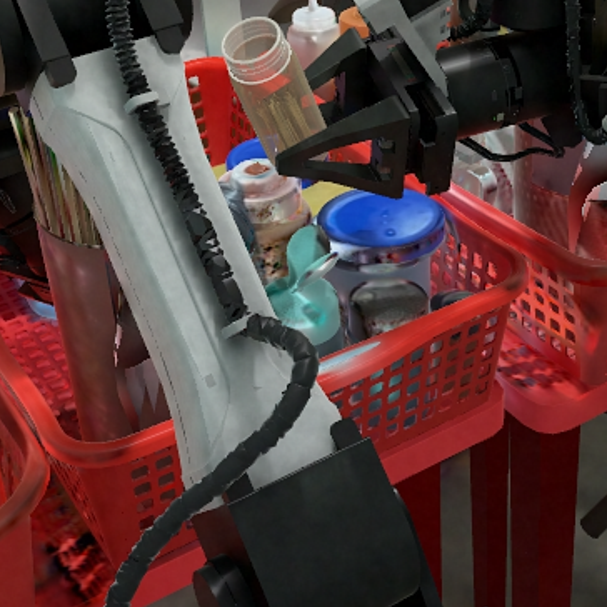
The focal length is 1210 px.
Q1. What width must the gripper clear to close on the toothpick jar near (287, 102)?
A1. about 1.6 in

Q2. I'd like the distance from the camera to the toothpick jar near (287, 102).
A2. about 26.7 in

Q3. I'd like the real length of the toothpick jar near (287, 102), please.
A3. about 3.1 in

